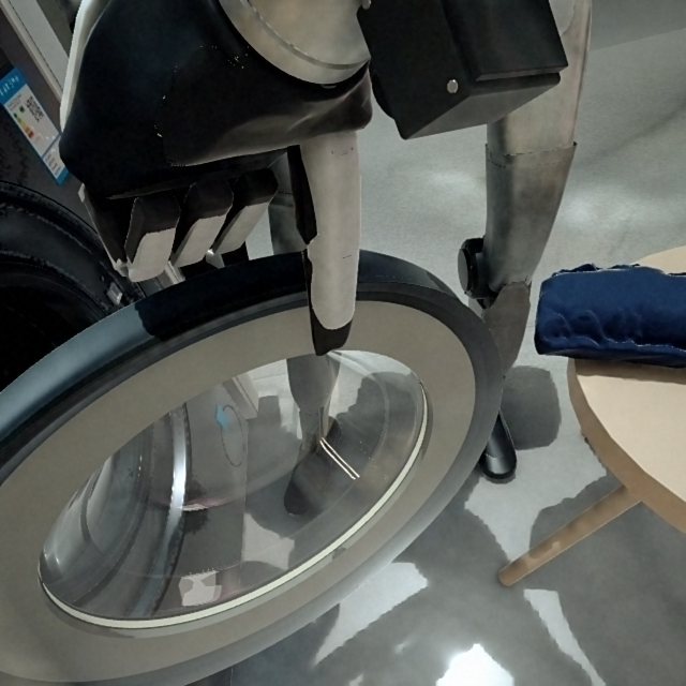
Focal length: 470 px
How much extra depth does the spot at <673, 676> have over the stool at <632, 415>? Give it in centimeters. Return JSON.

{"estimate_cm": 23.3}

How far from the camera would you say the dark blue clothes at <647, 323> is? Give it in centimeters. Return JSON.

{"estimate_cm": 39.4}

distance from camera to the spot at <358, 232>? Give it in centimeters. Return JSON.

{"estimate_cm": 19.9}

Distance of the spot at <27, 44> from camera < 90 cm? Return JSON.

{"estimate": true}

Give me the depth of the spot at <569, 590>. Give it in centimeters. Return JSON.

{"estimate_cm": 71.1}

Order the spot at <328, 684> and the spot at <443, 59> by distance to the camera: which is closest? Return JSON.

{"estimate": "spot at <443, 59>"}

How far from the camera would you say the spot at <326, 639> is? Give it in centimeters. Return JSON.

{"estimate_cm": 73.3}

